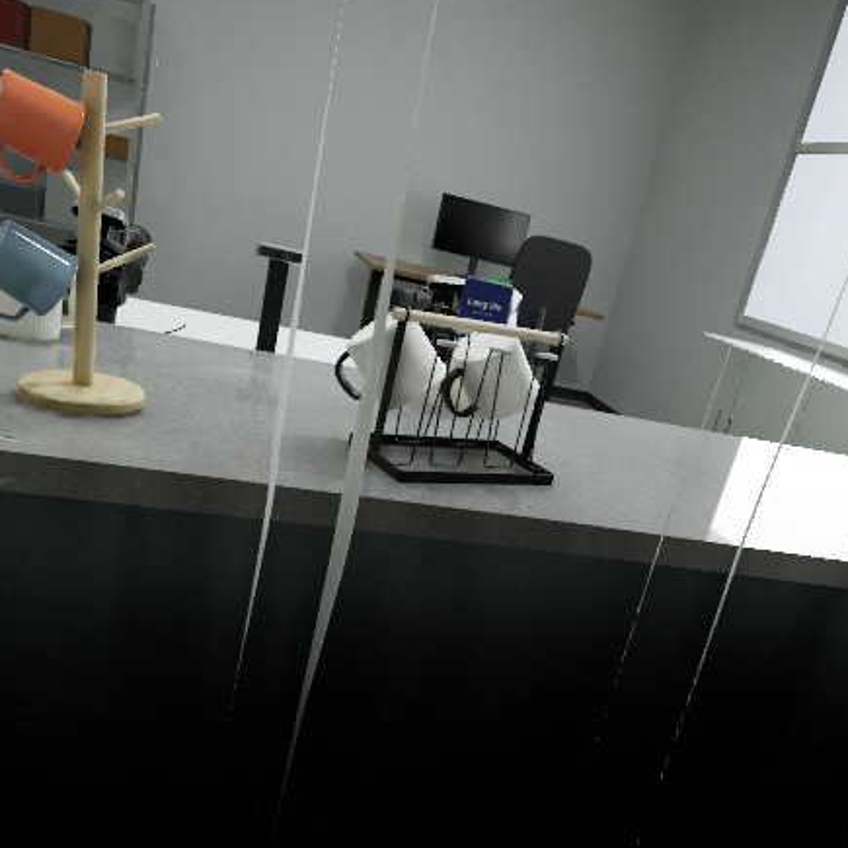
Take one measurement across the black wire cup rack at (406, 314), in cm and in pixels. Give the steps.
True span ≈ 18.9 cm
Edges: (457, 483), (484, 321)
Span in the image = sqrt((484 - 457)^2 + (483 - 321)^2) = 164 px
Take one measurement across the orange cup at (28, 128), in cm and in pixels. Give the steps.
True span ≈ 9.1 cm
Edges: (7, 175), (47, 88)
Span in the image = sqrt((47 - 7)^2 + (175 - 88)^2) = 96 px
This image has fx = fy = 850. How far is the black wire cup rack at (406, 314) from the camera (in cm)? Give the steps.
Distance = focal length * true span / span in the image = 850 * 18.9 / 164 = 98.0 cm
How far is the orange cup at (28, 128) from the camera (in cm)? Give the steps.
Distance = focal length * true span / span in the image = 850 * 9.1 / 96 = 80.6 cm
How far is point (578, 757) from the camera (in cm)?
107.8
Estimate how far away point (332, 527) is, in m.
0.870
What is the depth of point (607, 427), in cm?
148.0
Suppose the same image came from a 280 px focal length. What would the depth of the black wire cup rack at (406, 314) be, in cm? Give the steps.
Distance = focal length * true span / span in the image = 280 * 18.9 / 164 = 32.3 cm
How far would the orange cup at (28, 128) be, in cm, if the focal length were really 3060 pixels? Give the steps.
Distance = focal length * true span / span in the image = 3060 * 9.1 / 96 = 290.1 cm
